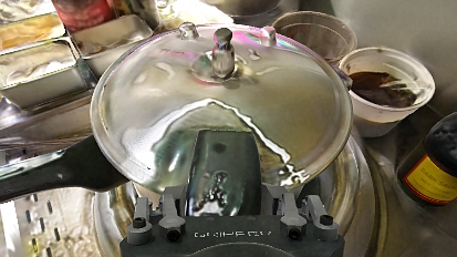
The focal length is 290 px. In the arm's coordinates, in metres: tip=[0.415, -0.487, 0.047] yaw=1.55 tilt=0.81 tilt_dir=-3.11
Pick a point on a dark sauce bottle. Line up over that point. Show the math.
Dark sauce bottle: pixel (434, 181)
Spot straight below the gripper: (223, 187)
Offset right in the picture ≈ 0.286 m
Offset up in the picture ≈ 0.072 m
Picture right, in the arm's axes = (cos(yaw), sin(yaw)) = (cos(1.55), sin(1.55)) = (0.021, 1.000)
Picture up, in the arm's axes = (-sin(yaw), cos(yaw)) = (-1.000, 0.021)
Move = offset right × picture right + offset up × picture up = 0.286 × (0.021, 1.000) + 0.072 × (-1.000, 0.021) = (-0.066, 0.288) m
Target = tip + move = (0.415, -0.487) + (-0.066, 0.288) = (0.349, -0.199) m
Length of the move = √((-0.066)² + 0.288²) = 0.295 m
Lined up to begin with (within 0.02 m)? 0.295 ≥ 0.02, so no
